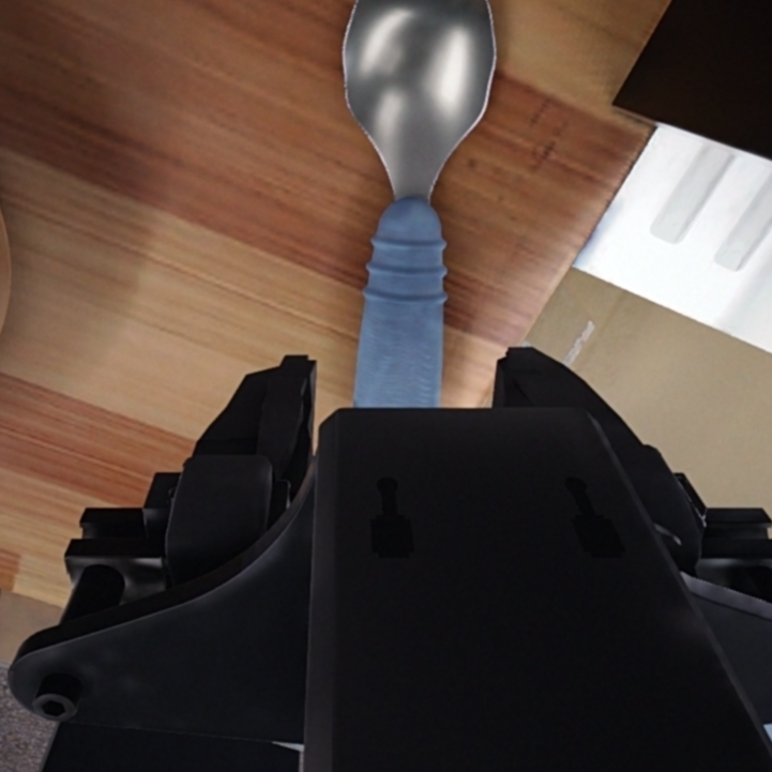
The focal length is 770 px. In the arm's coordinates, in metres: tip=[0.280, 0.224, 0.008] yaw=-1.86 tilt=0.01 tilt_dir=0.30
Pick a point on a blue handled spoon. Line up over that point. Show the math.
Blue handled spoon: at (410, 47)
Spot straight below the gripper: (390, 324)
Gap right in the picture ≈ 0.003 m
Gap up in the picture ≈ 0.058 m
Picture right, in the arm's axes = (cos(yaw), sin(yaw)) = (cos(-1.86), sin(-1.86)) = (-0.285, -0.958)
Picture up, in the arm's axes = (-sin(yaw), cos(yaw)) = (0.958, -0.285)
Move = gap right * picture right + gap up * picture up = 0.003 * (-0.285, -0.958) + 0.058 * (0.958, -0.285) = (0.055, -0.019) m
Goal = tip + move = (0.280, 0.224) + (0.055, -0.019) = (0.335, 0.205) m
Distance to move = sqrt(0.055^2 + (-0.019)^2) = 0.058 m
Lined up already (within 0.02 m)? 0.058 >= 0.02, so no
